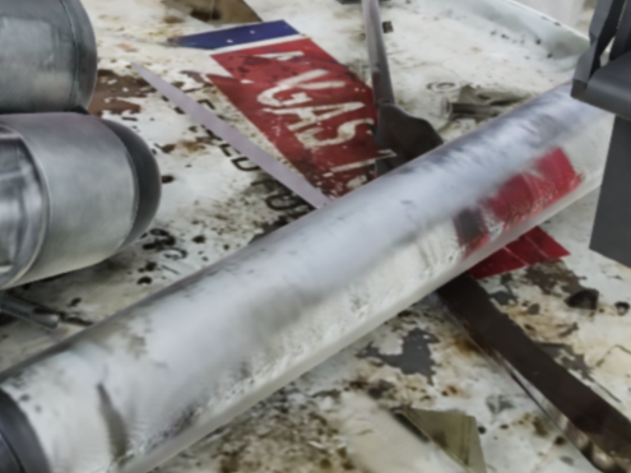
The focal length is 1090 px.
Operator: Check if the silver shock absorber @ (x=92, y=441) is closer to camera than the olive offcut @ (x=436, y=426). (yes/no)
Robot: yes
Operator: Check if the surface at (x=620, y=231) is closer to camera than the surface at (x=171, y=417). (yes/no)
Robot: no
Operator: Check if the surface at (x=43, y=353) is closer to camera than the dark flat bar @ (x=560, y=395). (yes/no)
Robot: yes
